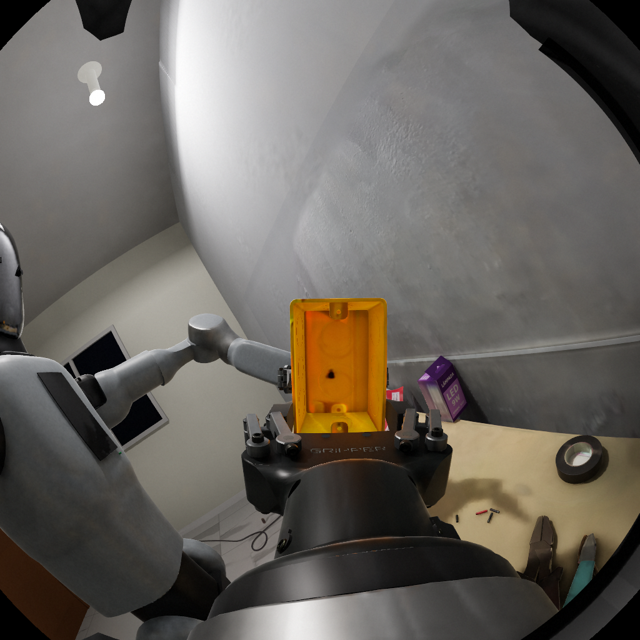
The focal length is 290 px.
estimated depth of the purple bulb carton at (445, 399) (centimetres) = 50.5
the purple bulb carton at (445, 399) left-right relation to gripper = right
the black tape roll at (570, 457) lateral offset from the fingertips (centimetres; count left as positive) = -31.2
required vertical gripper shift to the black tape roll at (570, 457), wrist frame (centimetres; positive means down) = +11.5
the purple bulb carton at (445, 399) offset above or below gripper aim (wrist camera) (centimetres; use signs: + is down) = +9.4
